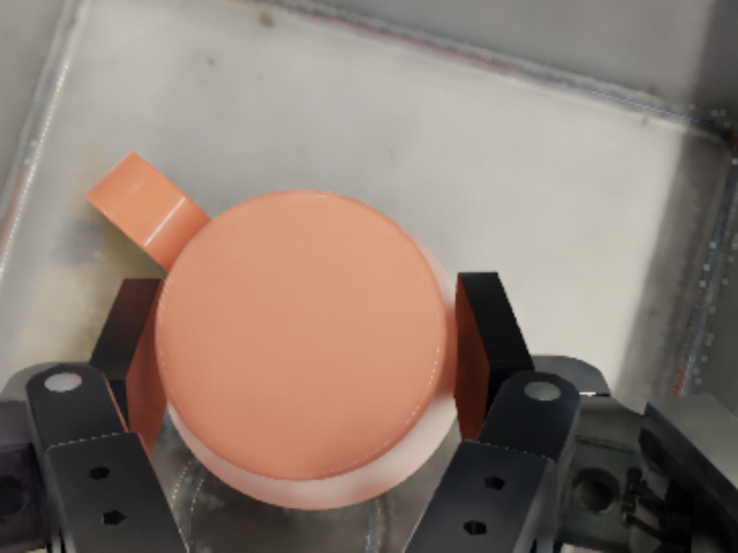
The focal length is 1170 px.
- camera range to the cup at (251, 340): 18 cm
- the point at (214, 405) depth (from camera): 18 cm
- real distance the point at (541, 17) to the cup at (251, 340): 9 cm
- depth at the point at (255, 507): 24 cm
